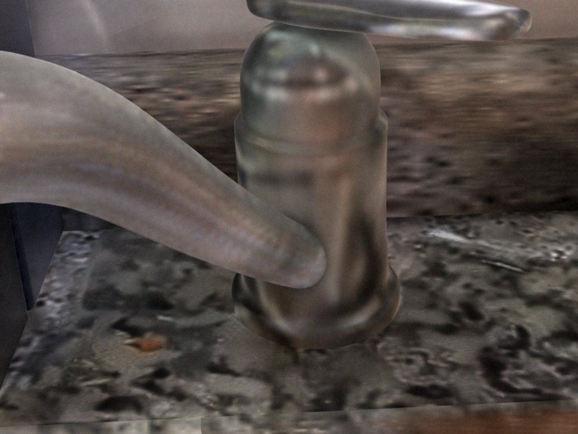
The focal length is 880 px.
Check whether pixel (31, 52) lies at a greater depth than pixel (18, 57).
1: Yes
2: No
1

In this picture, how far from the camera is pixel (349, 81)?
1: 0.811 metres
2: 0.136 metres
3: 0.448 metres
4: 0.247 metres
4

Pixel (226, 238) or pixel (356, 7): which one is farther away from the camera?
1: pixel (226, 238)
2: pixel (356, 7)
2

